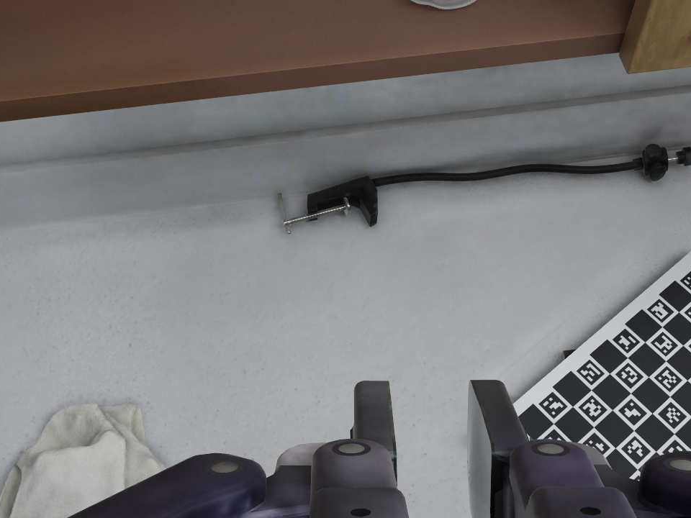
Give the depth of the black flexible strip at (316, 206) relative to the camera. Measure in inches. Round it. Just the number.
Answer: 46
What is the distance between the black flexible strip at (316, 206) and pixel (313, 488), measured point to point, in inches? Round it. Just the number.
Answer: 41
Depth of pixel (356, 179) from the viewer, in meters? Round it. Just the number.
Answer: 1.18
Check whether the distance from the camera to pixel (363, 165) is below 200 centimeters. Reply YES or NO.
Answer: YES
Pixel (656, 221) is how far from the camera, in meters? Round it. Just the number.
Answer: 1.17
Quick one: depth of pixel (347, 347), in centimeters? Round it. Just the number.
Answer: 107
